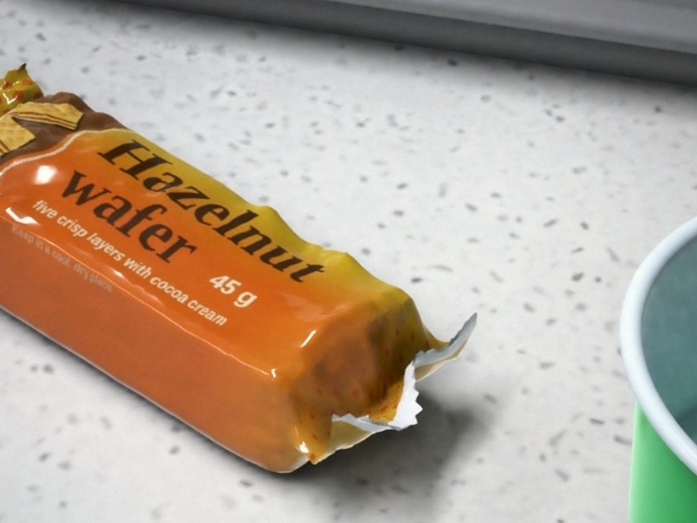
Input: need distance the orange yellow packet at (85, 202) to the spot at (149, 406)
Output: 1.6 inches
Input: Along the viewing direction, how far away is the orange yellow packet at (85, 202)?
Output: 27.2 inches
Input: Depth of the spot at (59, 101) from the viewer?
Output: 28.2 inches
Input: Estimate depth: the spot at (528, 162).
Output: 30.2 inches
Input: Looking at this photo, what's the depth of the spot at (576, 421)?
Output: 27.5 inches
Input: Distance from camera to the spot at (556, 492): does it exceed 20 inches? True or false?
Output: true
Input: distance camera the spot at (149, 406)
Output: 27.0 inches
